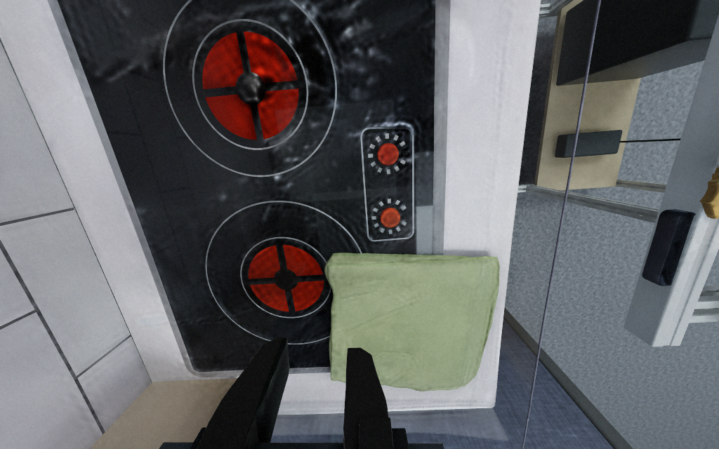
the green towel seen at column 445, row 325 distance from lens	156 millimeters
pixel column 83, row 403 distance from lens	147 millimeters
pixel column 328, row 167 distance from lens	135 millimeters
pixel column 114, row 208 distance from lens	149 millimeters
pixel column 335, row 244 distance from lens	148 millimeters
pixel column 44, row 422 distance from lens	129 millimeters
